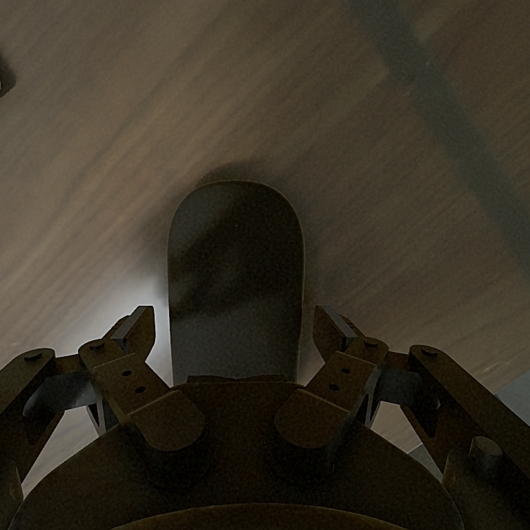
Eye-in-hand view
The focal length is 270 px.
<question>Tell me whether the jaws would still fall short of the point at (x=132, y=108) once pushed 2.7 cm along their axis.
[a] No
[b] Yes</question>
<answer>[a]</answer>
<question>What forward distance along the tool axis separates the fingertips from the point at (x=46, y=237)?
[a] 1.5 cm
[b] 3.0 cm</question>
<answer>[a]</answer>
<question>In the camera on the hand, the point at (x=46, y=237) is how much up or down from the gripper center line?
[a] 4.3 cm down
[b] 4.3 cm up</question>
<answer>[b]</answer>
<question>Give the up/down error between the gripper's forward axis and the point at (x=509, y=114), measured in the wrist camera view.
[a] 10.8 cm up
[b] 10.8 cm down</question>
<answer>[a]</answer>
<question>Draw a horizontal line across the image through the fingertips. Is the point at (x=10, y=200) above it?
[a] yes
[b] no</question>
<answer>[a]</answer>
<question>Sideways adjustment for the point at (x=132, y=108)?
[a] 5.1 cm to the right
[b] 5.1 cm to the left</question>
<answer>[b]</answer>
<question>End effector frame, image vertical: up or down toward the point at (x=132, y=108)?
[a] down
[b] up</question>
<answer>[b]</answer>
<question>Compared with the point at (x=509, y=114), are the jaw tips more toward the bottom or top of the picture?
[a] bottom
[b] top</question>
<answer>[a]</answer>
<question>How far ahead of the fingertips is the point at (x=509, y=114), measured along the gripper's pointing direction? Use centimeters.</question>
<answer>1.6 cm.</answer>
